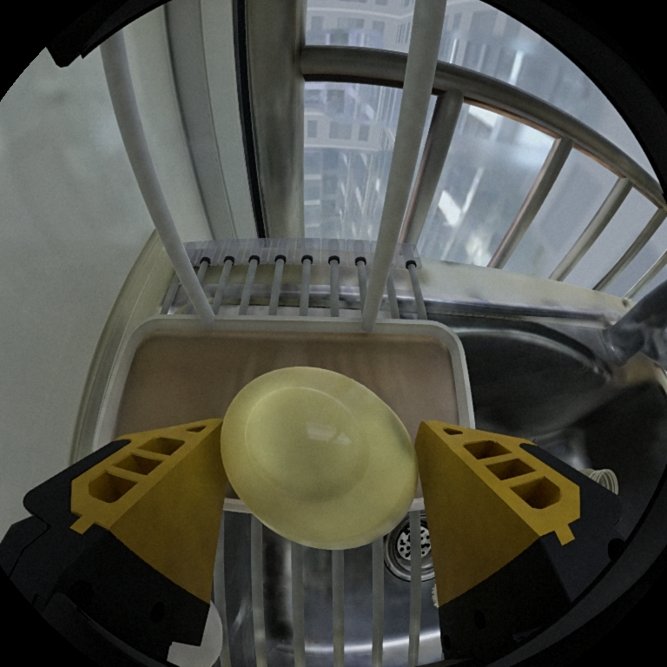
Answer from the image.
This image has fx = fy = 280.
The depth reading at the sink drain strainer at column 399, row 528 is 281 mm.
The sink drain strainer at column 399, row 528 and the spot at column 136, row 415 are 315 mm apart.
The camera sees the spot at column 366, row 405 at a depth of 73 mm.
